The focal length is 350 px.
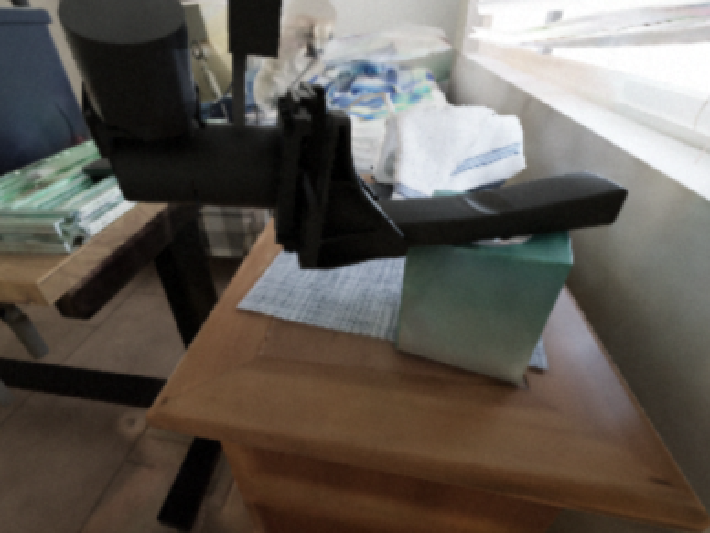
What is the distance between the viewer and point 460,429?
30.3 centimetres

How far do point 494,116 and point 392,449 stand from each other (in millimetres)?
600

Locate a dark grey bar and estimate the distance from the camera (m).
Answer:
(443, 228), 0.284 m

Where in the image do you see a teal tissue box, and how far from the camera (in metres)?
(507, 304), 0.307 metres

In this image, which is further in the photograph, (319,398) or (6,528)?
(6,528)

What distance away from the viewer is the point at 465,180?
693 mm

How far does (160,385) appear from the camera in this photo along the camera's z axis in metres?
0.903

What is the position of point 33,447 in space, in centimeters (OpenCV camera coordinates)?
(-90.5, 51.3, 82.2)

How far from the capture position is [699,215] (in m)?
0.411

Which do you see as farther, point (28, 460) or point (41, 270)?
point (28, 460)

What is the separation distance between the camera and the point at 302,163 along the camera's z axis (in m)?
0.254

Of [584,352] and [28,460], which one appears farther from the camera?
[28,460]

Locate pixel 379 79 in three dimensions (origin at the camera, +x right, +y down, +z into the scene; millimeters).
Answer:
(85, -858, 1737)

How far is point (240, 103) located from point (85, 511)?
3.358 feet

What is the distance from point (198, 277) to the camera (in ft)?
2.154

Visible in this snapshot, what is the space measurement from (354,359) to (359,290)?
4.55 inches

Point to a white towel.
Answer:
(474, 160)

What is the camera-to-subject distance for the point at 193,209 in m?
0.619

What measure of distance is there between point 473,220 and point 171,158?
0.217 meters

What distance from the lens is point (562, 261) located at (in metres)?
0.279
